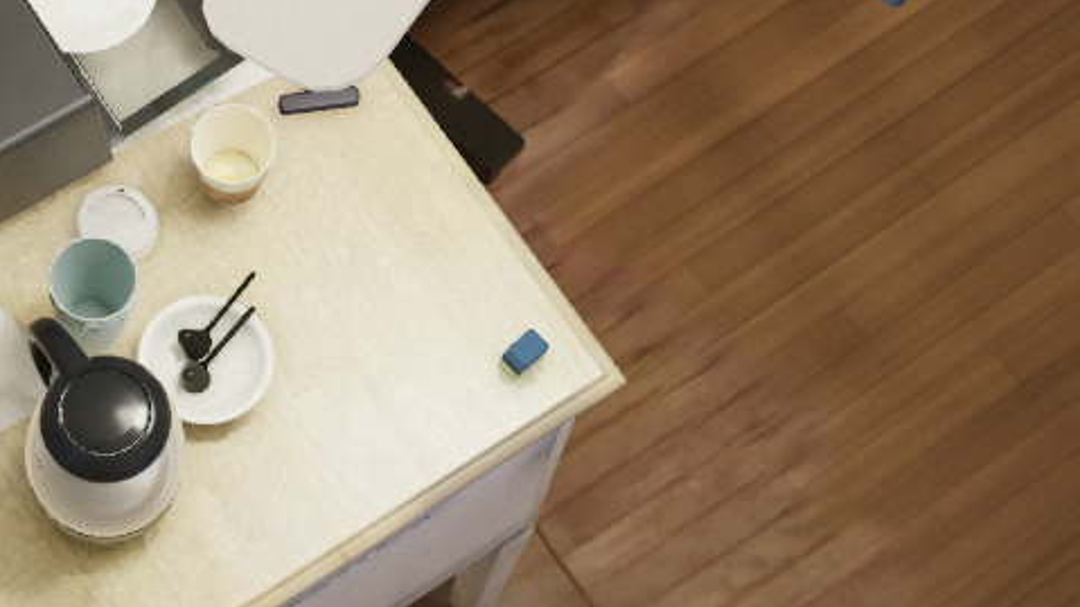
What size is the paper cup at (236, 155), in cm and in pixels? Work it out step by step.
Physical span ≈ 9.1 cm
Edge pixels: (189, 132), (267, 171)
Span in the image = √((267 - 189)² + (171 - 132)²) = 87 px
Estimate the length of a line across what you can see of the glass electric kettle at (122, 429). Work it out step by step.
Physical span ≈ 14.8 cm
Edge pixels: (29, 429), (182, 429)
Span in the image = 182 - 29 = 153 px
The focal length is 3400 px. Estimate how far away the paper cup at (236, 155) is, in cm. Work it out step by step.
Depth = focal length × physical span / span in the image = 3400 × 9.1 / 87 = 355.6 cm
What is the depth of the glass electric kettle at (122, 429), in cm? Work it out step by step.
Depth = focal length × physical span / span in the image = 3400 × 14.8 / 153 = 328.9 cm
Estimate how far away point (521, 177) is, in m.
4.60
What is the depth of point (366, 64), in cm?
207.9
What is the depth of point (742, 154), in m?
4.64
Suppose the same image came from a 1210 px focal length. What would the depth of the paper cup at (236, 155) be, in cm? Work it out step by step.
Depth = focal length × physical span / span in the image = 1210 × 9.1 / 87 = 126.6 cm
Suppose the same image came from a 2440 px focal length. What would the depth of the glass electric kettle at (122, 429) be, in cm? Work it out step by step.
Depth = focal length × physical span / span in the image = 2440 × 14.8 / 153 = 236.0 cm
